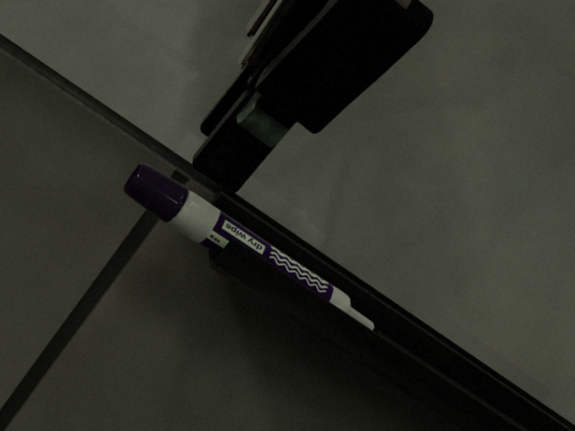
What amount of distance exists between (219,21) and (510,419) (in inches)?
11.24

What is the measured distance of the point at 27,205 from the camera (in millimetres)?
401

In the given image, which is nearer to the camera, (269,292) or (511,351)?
(269,292)

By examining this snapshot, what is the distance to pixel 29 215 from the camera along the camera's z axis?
1.322ft

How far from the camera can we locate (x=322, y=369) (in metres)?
0.454

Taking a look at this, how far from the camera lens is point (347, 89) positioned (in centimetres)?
25.5

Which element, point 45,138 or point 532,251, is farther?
point 532,251

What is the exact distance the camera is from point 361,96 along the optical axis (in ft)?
1.339

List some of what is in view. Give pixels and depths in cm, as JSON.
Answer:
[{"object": "pen", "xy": [209, 234], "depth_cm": 34.0}]

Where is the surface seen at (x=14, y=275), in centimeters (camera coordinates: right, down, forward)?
(-14.3, 3.2, 41.1)

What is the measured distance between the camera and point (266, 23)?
278 mm

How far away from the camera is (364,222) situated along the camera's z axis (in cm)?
43.1

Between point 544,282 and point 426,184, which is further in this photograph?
point 544,282

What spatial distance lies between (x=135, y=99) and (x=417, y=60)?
0.478ft

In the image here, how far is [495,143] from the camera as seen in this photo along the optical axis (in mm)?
426

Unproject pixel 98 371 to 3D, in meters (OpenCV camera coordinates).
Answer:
(-0.105, 0.086, 0.434)

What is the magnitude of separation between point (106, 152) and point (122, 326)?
97 mm

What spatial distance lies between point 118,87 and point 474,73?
0.184 meters
